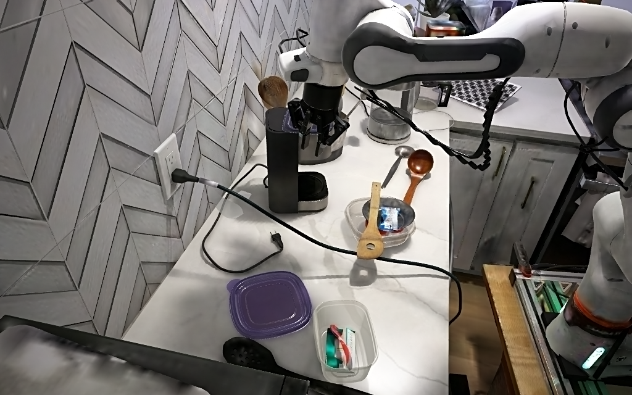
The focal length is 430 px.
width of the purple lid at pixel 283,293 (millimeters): 172
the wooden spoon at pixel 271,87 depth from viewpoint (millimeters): 1205
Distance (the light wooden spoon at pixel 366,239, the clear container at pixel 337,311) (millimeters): 204
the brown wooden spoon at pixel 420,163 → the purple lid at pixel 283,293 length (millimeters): 644
